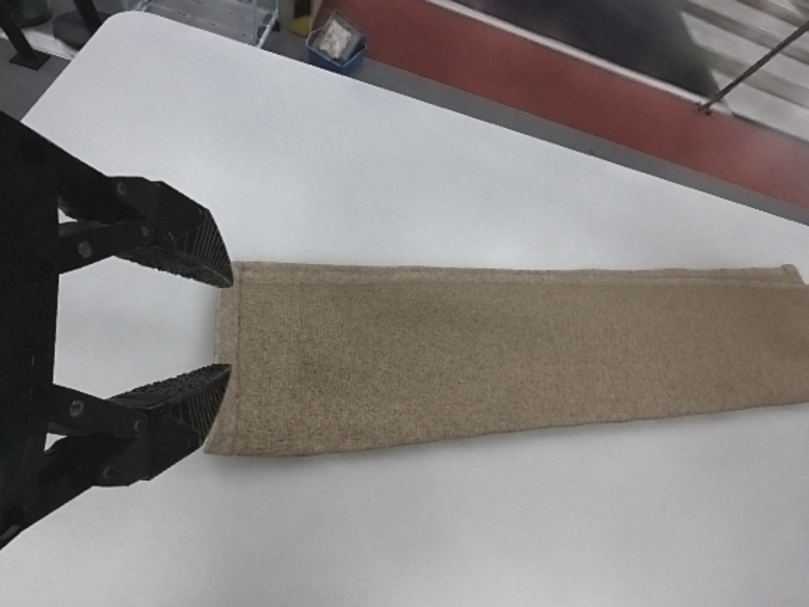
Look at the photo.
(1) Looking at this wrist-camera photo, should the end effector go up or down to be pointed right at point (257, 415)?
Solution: down
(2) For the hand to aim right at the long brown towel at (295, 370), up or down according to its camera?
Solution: down
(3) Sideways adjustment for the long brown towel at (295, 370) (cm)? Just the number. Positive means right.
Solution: +2.2
